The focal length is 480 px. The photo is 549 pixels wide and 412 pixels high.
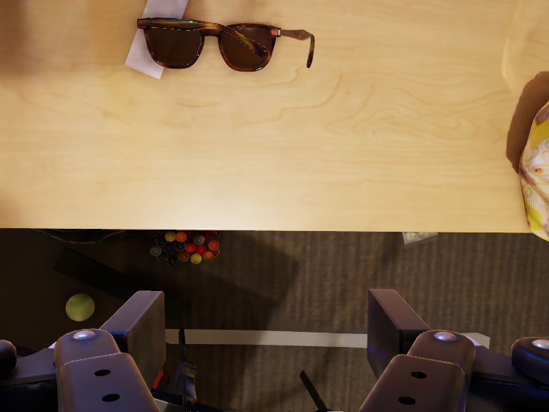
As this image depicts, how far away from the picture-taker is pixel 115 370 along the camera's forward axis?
0.08 m

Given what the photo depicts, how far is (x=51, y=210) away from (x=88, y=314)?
779 mm

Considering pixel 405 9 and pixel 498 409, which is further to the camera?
pixel 405 9

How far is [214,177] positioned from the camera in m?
0.50

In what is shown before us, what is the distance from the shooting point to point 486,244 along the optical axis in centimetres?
145.5

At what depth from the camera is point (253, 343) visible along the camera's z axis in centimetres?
133.1

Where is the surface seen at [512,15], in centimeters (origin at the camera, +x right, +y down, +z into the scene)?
(27.5, -21.9, 55.3)

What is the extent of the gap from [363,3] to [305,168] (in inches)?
7.30

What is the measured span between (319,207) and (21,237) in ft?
3.01

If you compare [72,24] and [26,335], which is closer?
[72,24]

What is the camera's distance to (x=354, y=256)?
136.4 cm

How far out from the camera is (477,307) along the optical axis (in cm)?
147.8

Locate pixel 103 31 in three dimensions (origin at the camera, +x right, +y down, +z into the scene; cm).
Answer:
(-16.4, -16.7, 46.1)

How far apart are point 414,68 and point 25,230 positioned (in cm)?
100.8

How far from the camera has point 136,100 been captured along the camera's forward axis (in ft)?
1.56

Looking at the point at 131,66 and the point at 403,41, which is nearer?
the point at 131,66

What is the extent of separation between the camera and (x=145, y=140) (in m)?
0.48
